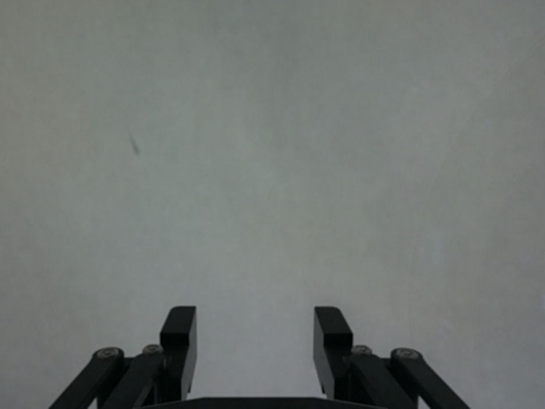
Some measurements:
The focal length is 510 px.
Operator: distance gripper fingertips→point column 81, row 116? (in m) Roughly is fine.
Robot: 0.16 metres
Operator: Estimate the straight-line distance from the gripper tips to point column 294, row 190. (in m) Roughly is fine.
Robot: 0.07 metres
